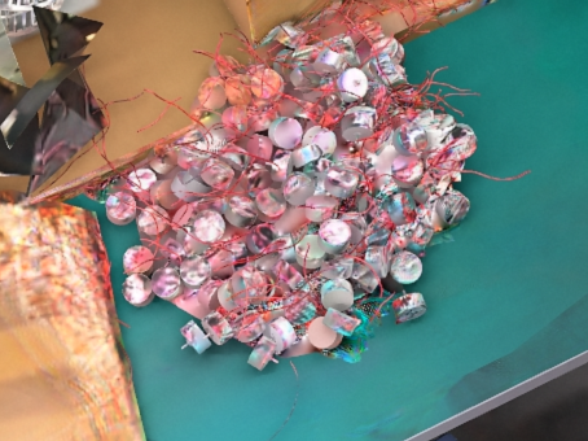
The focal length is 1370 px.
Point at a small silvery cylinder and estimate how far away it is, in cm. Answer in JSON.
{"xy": [406, 134], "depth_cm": 104.0}
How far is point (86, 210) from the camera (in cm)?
110.8
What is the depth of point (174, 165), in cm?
110.7
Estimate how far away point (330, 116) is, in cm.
106.1
